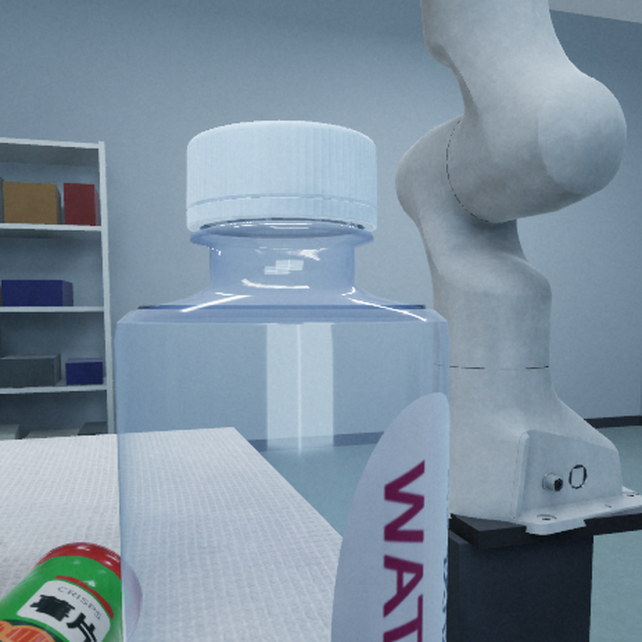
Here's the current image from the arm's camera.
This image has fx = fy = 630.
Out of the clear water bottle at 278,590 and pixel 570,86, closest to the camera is the clear water bottle at 278,590.
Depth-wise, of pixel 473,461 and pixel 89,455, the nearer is pixel 473,461.
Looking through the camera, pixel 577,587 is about 58.0 centimetres away.
